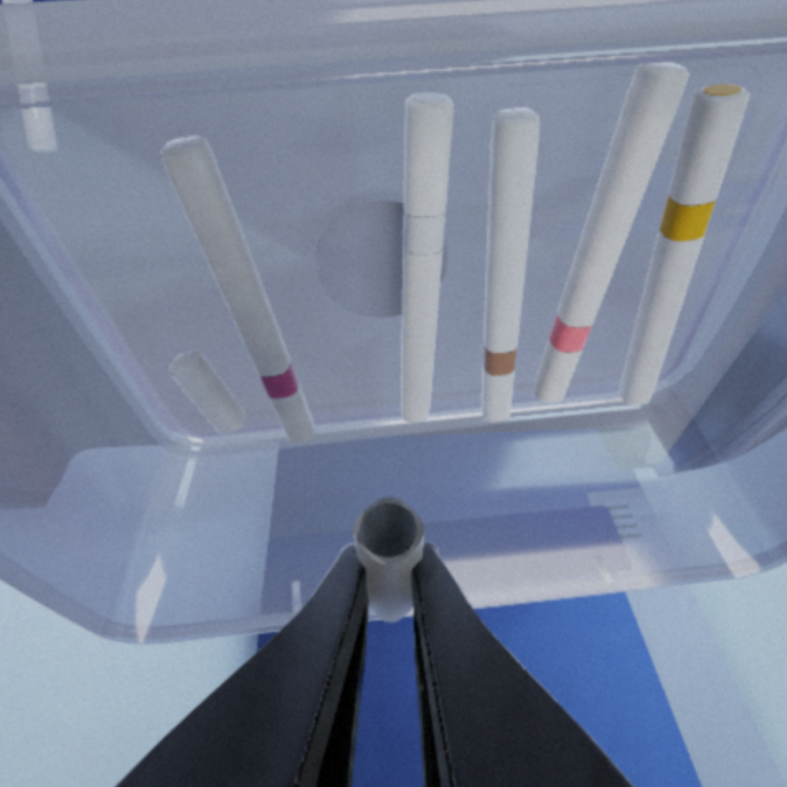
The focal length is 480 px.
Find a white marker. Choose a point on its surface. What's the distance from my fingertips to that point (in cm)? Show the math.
Where the fingertips would meet: pixel (390, 563), depth ~ 11.3 cm
White marker: pixel (418, 337), depth ~ 17.2 cm
Forward = object depth - fingertip depth = 17.2 - 11.3 = 5.9 cm
Right of the fingertips ~ 0.8 cm
Down from the fingertips ~ -5.8 cm
Distance = sqrt(forward**2 + right**2 + down**2) = sqrt(5.9**2 + 0.8**2 + (-5.8)**2) = 8.3 cm
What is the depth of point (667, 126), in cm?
12.9
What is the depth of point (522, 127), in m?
0.13
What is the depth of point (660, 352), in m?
0.19
